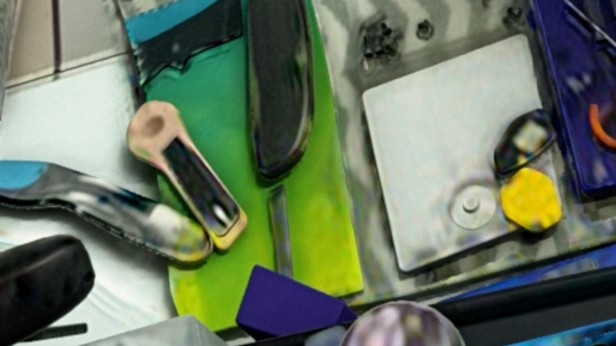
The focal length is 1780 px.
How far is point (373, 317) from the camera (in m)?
0.521
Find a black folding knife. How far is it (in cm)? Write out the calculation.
Position in the image: (282, 85)
Edge pixels: (249, 73), (313, 71)
Span in the image = √((313 - 249)² + (73 - 71)²) = 64 px
Physical span ≈ 2.6 cm
Depth = focal length · physical span / span in the image = 1780 · 2.6 / 64 = 72.3 cm
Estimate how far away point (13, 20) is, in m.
0.764
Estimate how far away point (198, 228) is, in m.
0.690
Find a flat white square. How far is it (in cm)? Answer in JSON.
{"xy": [424, 140], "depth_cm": 68.7}
